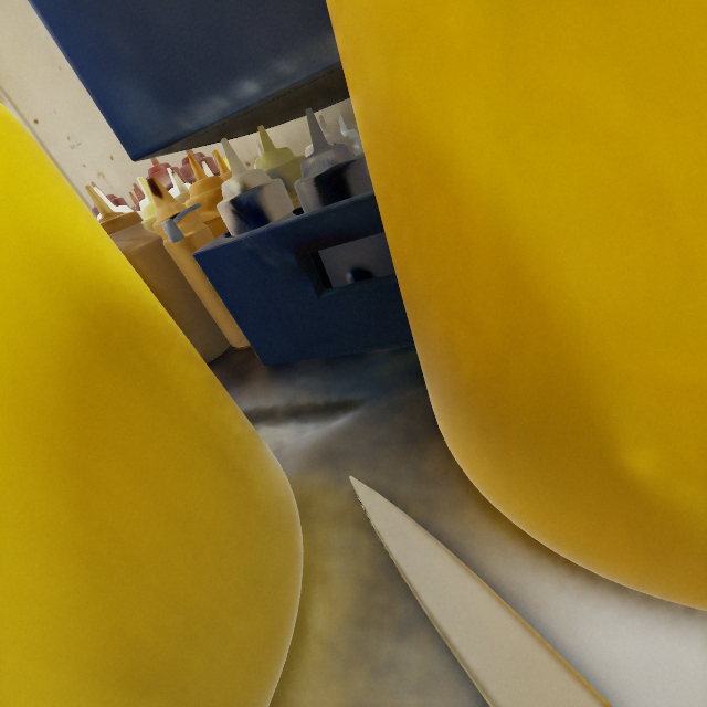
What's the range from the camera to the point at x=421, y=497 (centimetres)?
around 15.0 centimetres
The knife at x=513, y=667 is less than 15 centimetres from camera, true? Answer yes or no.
yes
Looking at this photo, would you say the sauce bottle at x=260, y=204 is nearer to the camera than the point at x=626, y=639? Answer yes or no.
no
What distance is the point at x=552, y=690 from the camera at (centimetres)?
around 8.7 centimetres
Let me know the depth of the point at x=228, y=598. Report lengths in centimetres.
around 7.8 centimetres
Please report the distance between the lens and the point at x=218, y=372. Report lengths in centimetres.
around 31.7 centimetres
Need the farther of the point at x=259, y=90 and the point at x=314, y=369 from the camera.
the point at x=314, y=369
